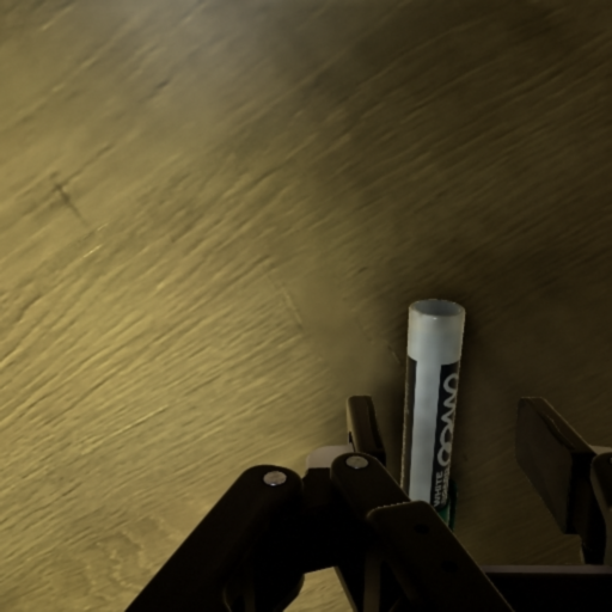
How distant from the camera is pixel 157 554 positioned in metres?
0.23

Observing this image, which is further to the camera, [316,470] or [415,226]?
[415,226]

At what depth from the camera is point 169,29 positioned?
0.16 meters

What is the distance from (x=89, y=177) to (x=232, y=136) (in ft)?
0.16

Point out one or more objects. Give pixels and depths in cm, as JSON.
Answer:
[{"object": "whiteboard marker", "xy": [434, 366], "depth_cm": 17.4}]

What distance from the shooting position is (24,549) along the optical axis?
22.9cm

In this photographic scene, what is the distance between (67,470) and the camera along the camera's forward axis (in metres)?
0.21

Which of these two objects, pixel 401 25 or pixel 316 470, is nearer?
pixel 316 470

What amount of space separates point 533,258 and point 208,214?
110 millimetres

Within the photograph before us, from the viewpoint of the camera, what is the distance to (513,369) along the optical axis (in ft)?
0.63

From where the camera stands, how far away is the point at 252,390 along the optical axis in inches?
7.85

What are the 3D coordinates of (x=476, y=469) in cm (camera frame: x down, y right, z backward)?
(6.4, 6.7, -20.8)

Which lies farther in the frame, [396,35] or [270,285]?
[270,285]

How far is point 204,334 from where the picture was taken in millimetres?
192

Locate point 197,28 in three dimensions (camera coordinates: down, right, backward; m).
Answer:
(-0.082, -0.032, -0.158)

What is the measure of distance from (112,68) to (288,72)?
54 millimetres

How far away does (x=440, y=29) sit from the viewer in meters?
0.16

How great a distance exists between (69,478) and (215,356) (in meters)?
0.08
